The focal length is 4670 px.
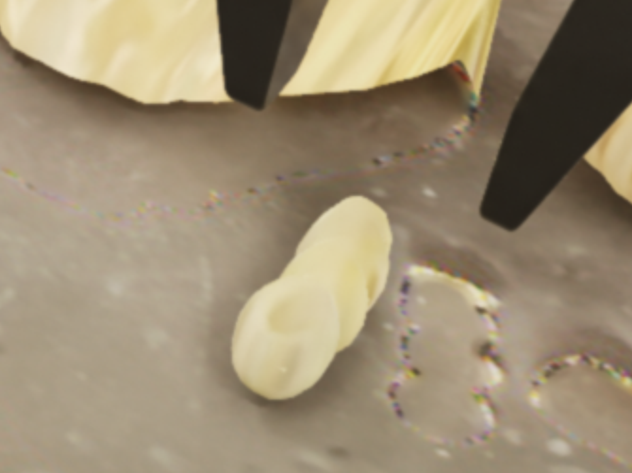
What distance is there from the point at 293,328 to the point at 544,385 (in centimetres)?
3.2

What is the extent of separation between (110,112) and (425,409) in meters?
0.050

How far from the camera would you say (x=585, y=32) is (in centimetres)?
42.0

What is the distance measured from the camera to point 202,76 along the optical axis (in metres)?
0.485

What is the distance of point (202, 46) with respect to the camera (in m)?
0.483

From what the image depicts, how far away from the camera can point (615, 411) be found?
471mm

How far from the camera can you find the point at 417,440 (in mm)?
458

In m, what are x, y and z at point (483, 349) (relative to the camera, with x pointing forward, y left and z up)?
(0.472, -0.017, -0.011)

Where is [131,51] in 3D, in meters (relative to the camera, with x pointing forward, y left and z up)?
(0.482, 0.019, 0.019)

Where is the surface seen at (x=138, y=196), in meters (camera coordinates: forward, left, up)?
(0.475, 0.018, 0.004)

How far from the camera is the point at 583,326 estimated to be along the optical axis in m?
0.480

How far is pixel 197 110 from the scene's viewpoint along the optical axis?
1.609 ft

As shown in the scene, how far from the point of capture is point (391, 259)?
480mm

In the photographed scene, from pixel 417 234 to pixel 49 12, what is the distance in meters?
0.044

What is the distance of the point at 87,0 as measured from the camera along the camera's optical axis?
479mm
